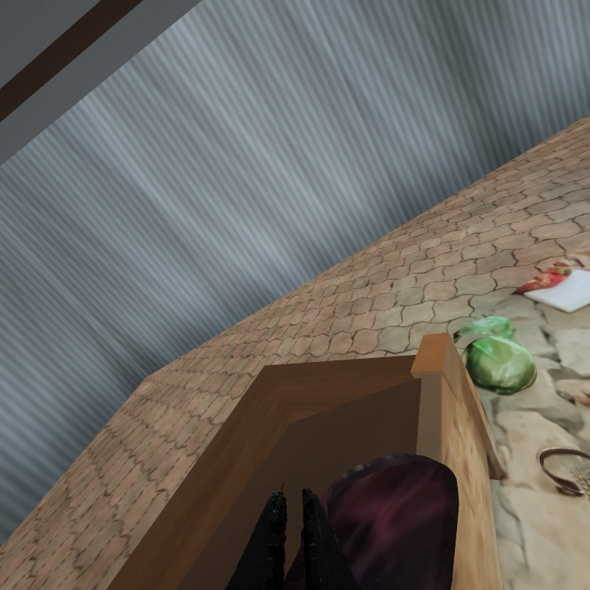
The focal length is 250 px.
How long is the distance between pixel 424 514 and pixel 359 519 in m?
0.04

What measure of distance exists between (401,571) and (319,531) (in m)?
0.14

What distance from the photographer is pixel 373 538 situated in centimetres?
13.9

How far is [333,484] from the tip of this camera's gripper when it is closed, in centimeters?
1.6

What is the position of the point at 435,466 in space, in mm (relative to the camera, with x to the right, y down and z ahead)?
(76, 92, 136)

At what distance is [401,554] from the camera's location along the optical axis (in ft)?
0.46

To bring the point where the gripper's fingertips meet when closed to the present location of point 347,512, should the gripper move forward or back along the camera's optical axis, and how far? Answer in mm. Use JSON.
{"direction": "forward", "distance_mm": 40}

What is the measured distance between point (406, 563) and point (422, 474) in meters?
0.06

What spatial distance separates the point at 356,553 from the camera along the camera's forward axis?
0.427 ft

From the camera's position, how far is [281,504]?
76 mm

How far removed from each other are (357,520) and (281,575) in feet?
0.25

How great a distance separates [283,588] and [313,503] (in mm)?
21

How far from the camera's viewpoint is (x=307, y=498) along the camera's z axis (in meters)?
0.07

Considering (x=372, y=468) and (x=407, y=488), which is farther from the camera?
(x=407, y=488)

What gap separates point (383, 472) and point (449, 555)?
7.4 centimetres

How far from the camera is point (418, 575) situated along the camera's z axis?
0.480 feet

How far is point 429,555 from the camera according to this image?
14.3 cm

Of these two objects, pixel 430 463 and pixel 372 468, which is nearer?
pixel 372 468

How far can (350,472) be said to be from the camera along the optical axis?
0.314 feet

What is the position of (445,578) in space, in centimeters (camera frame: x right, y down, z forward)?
(8.4, 15.7, 14.0)

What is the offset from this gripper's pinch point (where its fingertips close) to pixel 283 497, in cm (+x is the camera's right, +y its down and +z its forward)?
(-0.3, -0.7, -0.5)

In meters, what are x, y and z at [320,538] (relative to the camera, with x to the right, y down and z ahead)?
(0.006, 0.060, 0.062)

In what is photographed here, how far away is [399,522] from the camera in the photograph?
14.3 centimetres

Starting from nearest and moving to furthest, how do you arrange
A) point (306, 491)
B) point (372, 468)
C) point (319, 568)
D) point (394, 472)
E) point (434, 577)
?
1. point (319, 568)
2. point (306, 491)
3. point (372, 468)
4. point (394, 472)
5. point (434, 577)

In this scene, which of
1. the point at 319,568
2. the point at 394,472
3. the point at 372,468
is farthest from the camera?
the point at 394,472

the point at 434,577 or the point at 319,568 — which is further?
the point at 434,577
